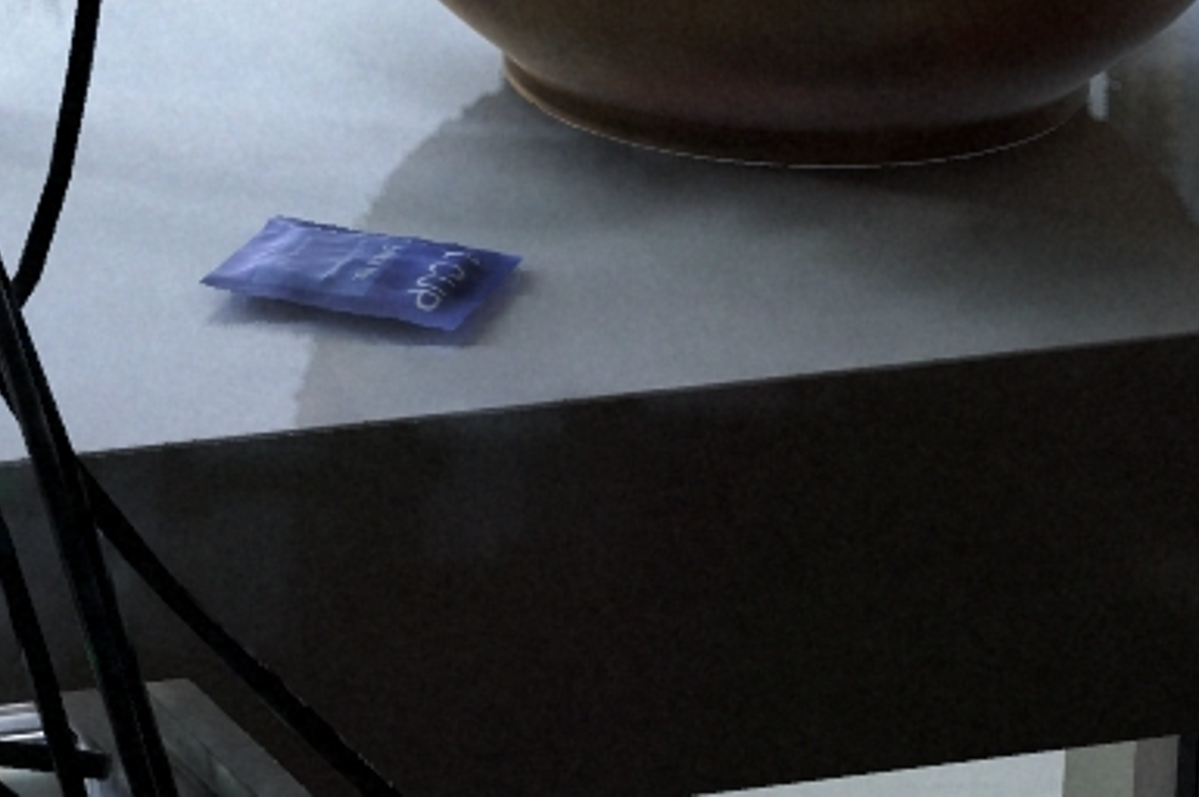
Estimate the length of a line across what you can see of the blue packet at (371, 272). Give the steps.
Physical size ≈ 7.2 cm
Edge pixels: (237, 249), (488, 293)
Size in pixels = √((488 - 237)² + (293 - 249)²) = 255 px
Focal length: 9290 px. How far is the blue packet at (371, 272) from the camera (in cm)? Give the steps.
Depth = focal length × physical size / size in pixels = 9290 × 7.2 / 255 = 262.3 cm
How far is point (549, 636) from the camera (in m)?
2.497
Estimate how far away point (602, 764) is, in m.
2.515
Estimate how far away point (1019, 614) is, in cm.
255.0
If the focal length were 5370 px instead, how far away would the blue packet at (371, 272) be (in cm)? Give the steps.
Depth = focal length × physical size / size in pixels = 5370 × 7.2 / 255 = 151.6 cm
